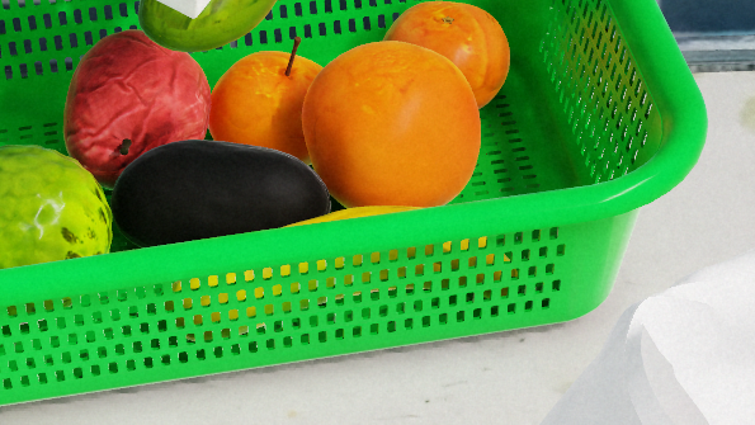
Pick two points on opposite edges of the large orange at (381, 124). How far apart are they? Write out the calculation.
True size ≈ 7.8 cm
Endpoints: (302, 124), (480, 124)
Size in the image = 480 - 302 = 178 px
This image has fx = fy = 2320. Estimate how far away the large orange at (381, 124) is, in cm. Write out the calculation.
Distance = focal length · true size / size in the image = 2320 · 7.8 / 178 = 101.7 cm
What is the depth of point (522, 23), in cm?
110.7
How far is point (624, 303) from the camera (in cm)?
98.9
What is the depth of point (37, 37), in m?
1.094
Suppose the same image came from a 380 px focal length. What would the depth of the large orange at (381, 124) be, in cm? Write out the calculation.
Distance = focal length · true size / size in the image = 380 · 7.8 / 178 = 16.7 cm
